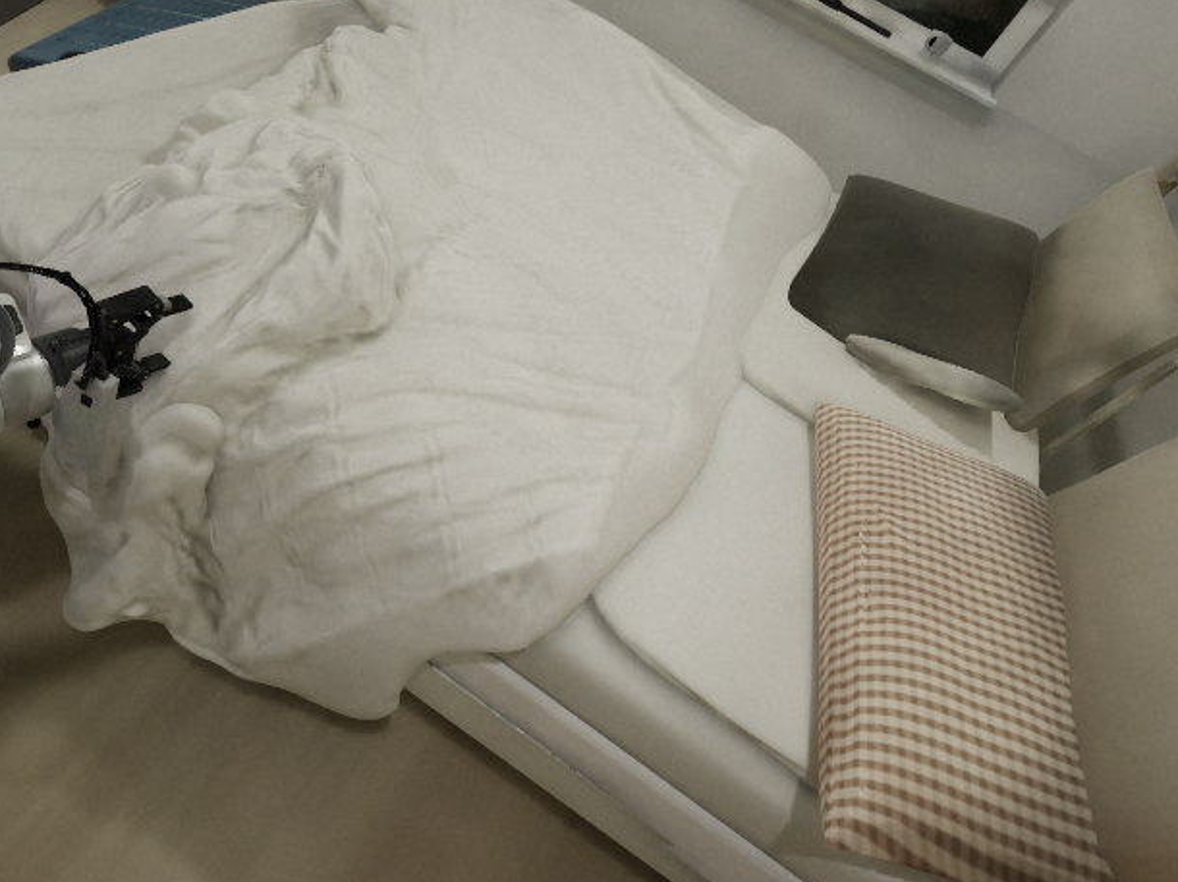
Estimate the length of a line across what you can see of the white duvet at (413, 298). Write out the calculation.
Real size ≈ 158.9 cm
Opposite edges: (187, 648), (597, 15)
Apparent size = √((597 − 187)² + (648 − 15)²) = 754 px
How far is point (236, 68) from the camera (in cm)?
147.6
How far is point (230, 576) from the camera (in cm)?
104.5
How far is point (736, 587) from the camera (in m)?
1.039
